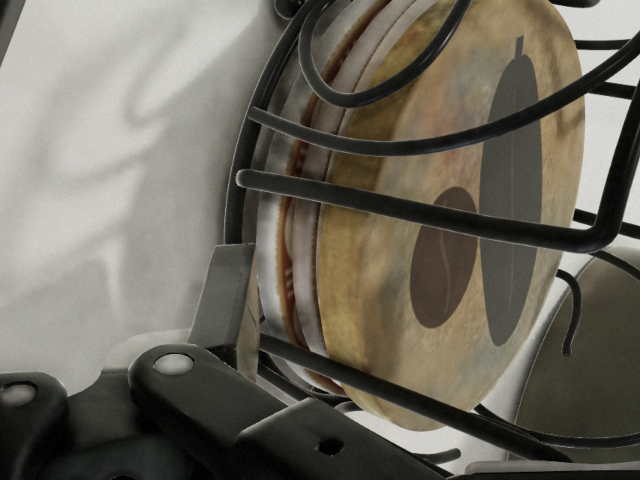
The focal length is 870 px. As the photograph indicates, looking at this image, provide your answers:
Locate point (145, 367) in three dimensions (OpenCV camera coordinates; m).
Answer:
(-0.022, 0.016, 0.110)

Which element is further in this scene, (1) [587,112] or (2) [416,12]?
(1) [587,112]

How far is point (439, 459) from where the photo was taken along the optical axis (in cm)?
19.1

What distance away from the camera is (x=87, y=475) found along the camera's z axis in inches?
4.19

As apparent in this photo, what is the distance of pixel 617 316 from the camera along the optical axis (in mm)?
333

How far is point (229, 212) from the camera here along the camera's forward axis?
0.169 metres

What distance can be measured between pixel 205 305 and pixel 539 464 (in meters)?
0.057

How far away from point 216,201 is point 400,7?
0.054 metres

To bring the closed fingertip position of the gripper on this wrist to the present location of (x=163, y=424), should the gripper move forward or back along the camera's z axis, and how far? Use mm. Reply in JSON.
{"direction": "back", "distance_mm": 66}

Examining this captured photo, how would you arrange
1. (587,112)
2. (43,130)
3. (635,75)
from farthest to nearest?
(635,75) → (587,112) → (43,130)

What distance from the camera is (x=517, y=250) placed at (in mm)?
206

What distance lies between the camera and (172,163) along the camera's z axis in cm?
16.5

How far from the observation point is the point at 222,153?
0.574ft

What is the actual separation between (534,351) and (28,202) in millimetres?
244

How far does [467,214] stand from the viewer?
0.452 ft

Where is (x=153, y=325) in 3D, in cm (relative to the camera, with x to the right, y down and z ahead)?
(-3.3, 1.7, 17.2)

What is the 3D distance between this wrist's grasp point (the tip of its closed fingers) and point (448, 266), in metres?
0.011

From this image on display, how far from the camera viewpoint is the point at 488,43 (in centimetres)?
16.9

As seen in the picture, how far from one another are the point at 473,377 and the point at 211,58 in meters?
0.096

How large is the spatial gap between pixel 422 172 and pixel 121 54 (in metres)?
0.058

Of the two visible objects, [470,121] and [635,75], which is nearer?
[470,121]

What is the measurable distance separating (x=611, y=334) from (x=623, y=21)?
0.119m

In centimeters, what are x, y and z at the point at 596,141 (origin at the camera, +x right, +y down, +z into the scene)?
(10.8, -3.9, 33.8)

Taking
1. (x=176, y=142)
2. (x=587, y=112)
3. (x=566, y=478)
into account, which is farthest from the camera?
(x=587, y=112)

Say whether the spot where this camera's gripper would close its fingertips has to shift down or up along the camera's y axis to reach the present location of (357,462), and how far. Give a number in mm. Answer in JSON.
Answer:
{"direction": "down", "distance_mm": 18}

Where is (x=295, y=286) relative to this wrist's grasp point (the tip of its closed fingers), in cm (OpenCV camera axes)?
(-3.6, 0.6, 0.5)

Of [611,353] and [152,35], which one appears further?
[611,353]
